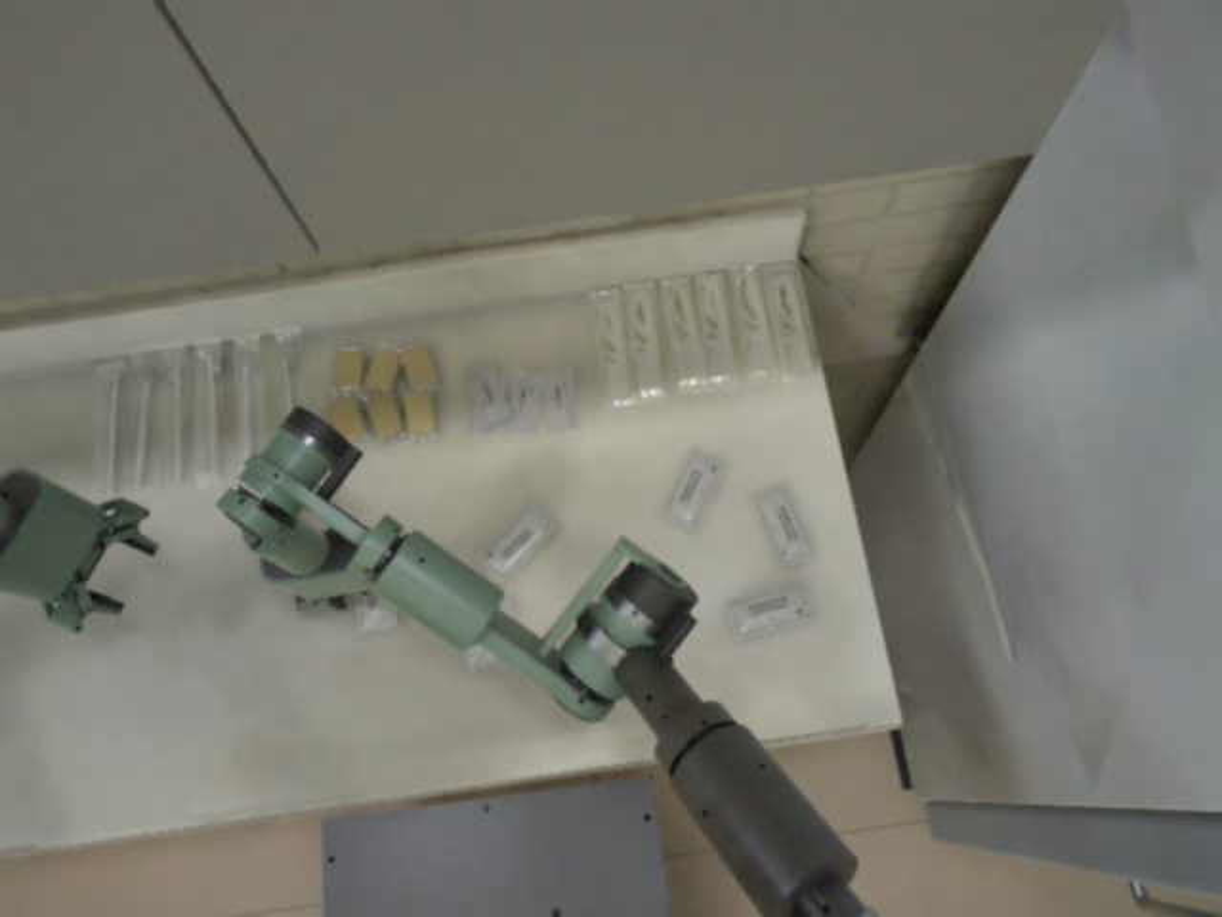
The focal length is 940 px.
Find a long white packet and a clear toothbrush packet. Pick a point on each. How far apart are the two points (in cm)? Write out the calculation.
Long white packet: pixel (615, 327), depth ≈ 119.6 cm
Clear toothbrush packet: pixel (146, 490), depth ≈ 115.7 cm
Gap in the image plane ≈ 61.6 cm
Depth gap = 119.6 - 115.7 = 3.9 cm
Distance = √(gap in the image plane² + depth gap²) = √(61.6² + 3.9²) = 61.7 cm
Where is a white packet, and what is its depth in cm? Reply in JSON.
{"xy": [493, 392], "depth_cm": 117.4}
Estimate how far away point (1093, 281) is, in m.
0.883
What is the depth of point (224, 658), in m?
1.088
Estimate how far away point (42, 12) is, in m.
0.358
